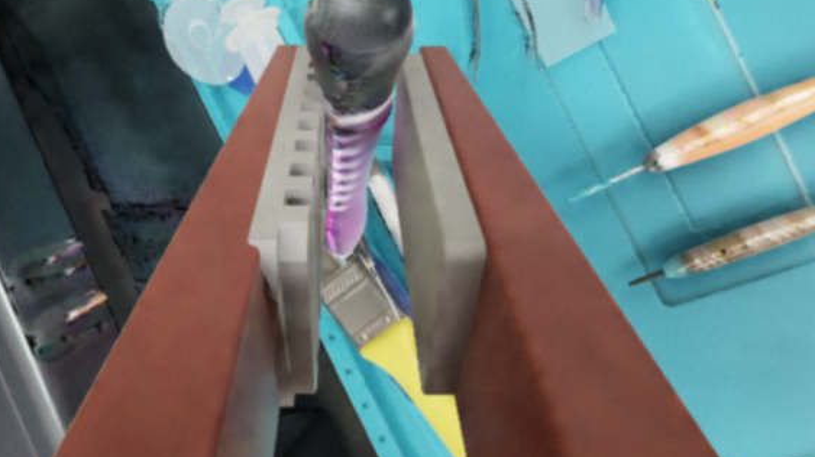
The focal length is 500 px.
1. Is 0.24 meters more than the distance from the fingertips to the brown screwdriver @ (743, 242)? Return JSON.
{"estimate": true}
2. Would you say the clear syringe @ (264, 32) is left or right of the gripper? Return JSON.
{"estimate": "left"}
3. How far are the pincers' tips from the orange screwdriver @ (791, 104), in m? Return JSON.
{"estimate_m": 0.145}
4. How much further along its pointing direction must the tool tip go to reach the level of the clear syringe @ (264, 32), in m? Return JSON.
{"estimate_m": 0.123}
